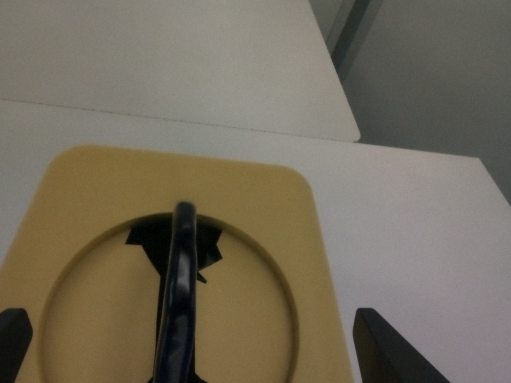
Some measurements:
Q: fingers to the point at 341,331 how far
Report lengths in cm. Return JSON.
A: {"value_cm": 11.4}
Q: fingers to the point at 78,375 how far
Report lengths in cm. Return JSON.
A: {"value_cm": 8.6}
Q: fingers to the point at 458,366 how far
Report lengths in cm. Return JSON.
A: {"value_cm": 37.6}
